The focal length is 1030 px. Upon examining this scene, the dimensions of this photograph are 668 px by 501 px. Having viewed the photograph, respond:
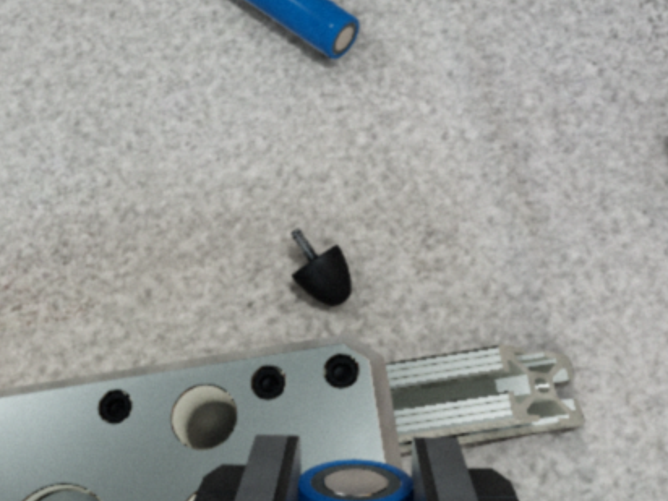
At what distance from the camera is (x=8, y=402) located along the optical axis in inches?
11.72

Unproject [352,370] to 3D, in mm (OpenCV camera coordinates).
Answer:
(5, 34, 291)

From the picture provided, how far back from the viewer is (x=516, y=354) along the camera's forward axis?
13.14 inches

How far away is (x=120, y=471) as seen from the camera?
0.938 ft

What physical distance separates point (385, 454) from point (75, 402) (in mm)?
91

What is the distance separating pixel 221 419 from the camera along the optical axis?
12.01 inches

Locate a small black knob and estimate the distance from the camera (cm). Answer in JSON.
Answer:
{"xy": [333, 273], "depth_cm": 35.5}

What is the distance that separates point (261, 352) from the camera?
29.7 centimetres

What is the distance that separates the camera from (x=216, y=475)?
0.15m

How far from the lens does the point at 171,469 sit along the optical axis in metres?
0.28

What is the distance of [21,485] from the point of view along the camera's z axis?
0.29 metres

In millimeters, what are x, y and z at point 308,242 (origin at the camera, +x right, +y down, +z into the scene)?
(-9, -3, 363)
